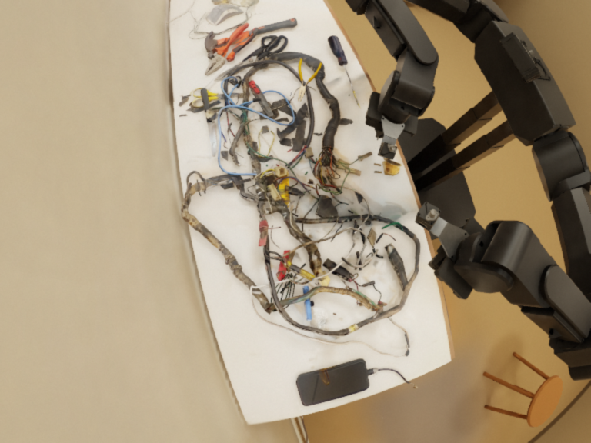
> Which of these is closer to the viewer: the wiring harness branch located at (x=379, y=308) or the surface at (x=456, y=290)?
surface at (x=456, y=290)
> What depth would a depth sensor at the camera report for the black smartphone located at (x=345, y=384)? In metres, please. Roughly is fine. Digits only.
0.52
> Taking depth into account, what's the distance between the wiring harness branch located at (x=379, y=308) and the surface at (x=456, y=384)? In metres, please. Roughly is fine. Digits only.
1.40
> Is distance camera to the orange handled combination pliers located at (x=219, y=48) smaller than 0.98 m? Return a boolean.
true
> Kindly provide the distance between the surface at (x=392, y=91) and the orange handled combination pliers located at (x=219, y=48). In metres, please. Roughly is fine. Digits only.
0.50
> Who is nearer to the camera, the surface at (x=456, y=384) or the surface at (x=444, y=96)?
surface at (x=456, y=384)
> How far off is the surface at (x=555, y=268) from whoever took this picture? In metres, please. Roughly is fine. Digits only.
0.20
